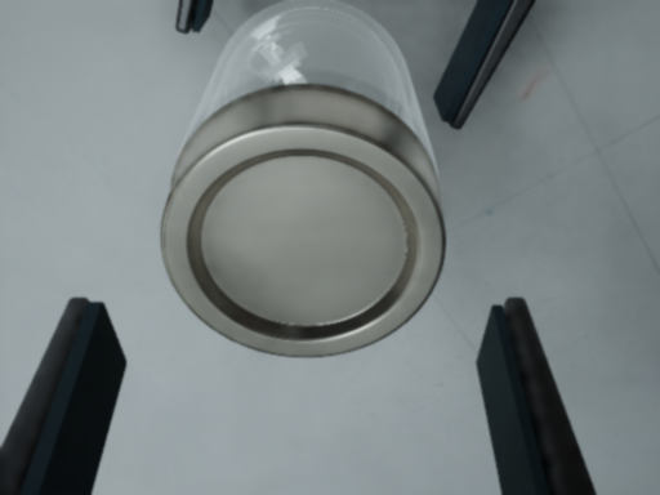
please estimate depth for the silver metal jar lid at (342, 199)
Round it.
About 6 inches.
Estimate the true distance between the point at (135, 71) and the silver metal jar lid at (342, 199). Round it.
About 5 inches.
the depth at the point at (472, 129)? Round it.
About 10 inches.
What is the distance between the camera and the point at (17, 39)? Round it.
About 9 inches.
